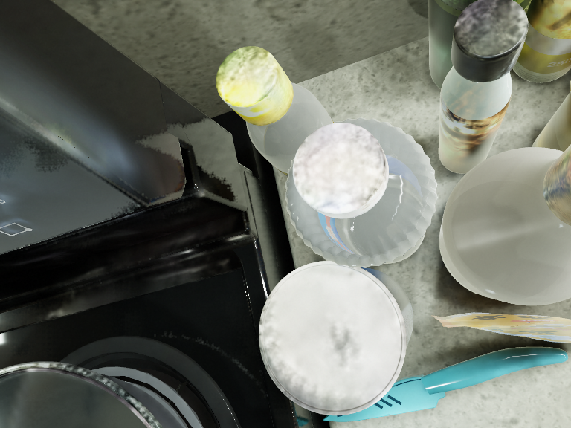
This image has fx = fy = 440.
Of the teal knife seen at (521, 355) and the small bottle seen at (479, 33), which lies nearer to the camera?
small bottle
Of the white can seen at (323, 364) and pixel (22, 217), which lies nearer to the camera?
pixel (22, 217)
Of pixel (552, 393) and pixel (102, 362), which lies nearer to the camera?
pixel (552, 393)
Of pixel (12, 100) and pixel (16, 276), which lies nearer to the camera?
pixel (12, 100)
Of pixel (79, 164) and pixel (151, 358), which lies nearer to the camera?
pixel (79, 164)
